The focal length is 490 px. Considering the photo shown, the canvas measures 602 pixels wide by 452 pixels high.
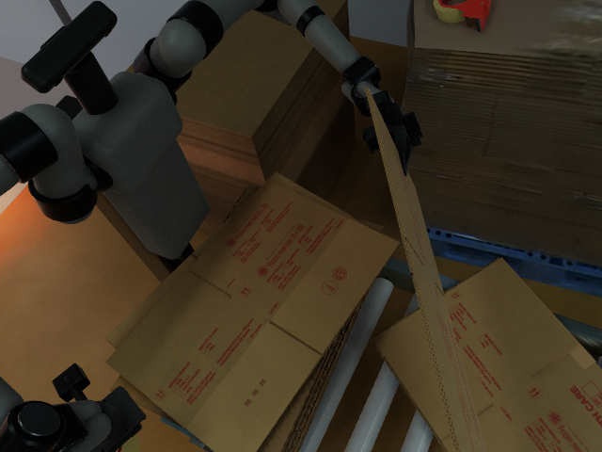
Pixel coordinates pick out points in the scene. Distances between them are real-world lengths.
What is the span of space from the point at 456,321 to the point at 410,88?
0.660 m

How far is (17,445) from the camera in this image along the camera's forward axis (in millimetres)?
559

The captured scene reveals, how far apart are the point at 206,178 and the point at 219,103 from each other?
352 mm

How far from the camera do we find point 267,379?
36.12 inches

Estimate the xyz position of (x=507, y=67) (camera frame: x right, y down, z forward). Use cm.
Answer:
(51.4, -39.5, 120.7)

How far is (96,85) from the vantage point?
2.673ft

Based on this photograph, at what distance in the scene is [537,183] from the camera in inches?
60.01

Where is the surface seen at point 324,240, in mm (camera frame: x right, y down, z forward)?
(50, 32, 1071)

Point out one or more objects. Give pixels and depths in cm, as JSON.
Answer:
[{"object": "tape cutter", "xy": [479, 8], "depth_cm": 121.2}, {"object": "flat carton", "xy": [277, 433], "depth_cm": 87.4}]

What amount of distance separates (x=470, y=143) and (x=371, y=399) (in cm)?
83.1

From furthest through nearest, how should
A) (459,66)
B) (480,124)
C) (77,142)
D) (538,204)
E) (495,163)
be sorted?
(538,204) > (495,163) > (480,124) > (459,66) > (77,142)

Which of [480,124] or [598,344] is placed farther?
[480,124]

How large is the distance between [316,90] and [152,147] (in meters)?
1.044

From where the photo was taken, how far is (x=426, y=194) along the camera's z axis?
1773 mm

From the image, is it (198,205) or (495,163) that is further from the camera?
(495,163)

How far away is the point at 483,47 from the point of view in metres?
1.207

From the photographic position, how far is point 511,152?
1445 millimetres

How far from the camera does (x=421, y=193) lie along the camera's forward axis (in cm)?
177.7
